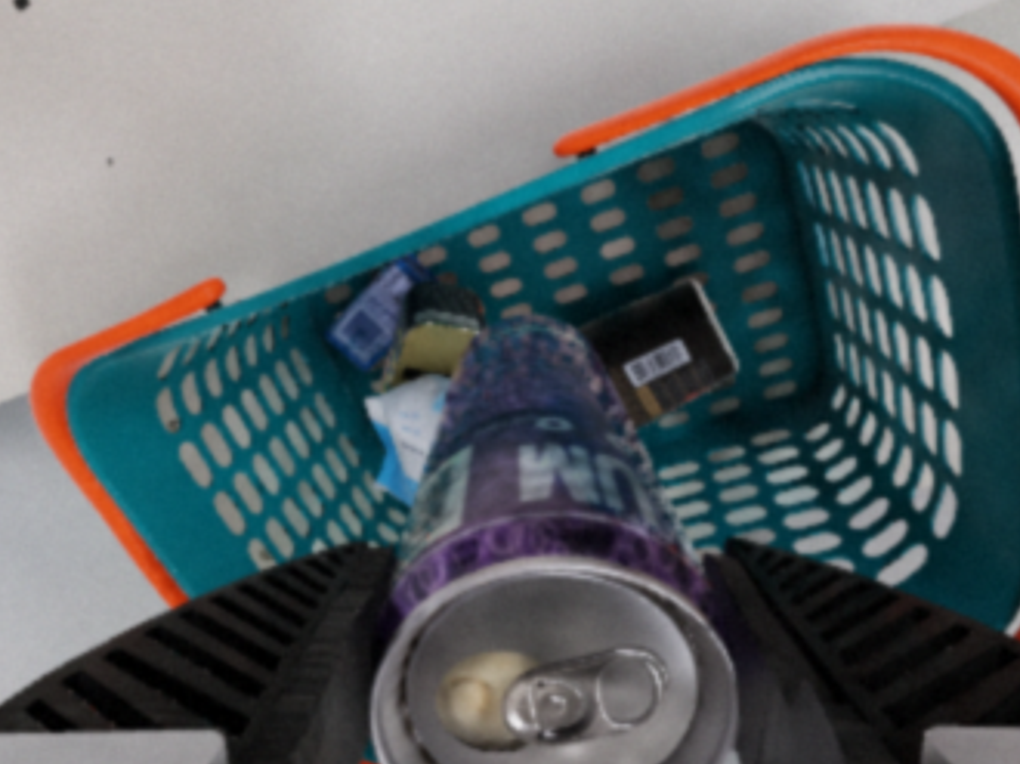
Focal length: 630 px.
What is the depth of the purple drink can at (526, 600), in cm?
9.4
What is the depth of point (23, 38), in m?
0.236
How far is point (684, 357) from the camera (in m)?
0.350
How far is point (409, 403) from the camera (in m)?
0.346
